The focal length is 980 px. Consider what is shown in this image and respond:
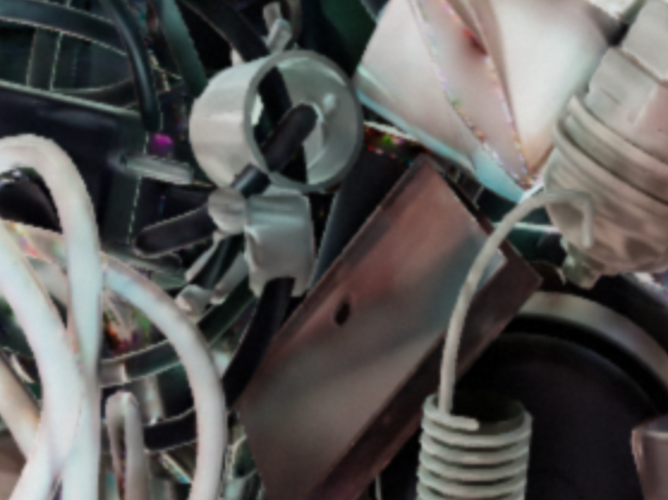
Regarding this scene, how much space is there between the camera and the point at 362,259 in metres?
0.198

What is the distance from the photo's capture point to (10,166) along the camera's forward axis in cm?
19.9

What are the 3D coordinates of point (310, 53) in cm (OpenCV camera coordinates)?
(-0.5, -4.0, 19.9)

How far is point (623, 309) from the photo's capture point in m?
0.203

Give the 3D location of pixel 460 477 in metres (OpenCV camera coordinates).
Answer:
(0.021, 0.038, 0.165)

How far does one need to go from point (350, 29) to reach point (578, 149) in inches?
3.35

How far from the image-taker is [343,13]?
22.9cm

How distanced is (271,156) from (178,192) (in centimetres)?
6.0

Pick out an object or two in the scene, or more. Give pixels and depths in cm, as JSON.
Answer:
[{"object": "coil spring", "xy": [480, 479], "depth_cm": 16.4}]

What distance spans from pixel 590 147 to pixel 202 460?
9.3 centimetres

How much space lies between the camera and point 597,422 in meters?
0.175

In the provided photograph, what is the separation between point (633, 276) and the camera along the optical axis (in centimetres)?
20.1

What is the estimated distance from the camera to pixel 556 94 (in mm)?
177

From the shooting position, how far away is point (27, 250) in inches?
7.64

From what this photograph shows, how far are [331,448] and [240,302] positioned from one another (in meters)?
0.047
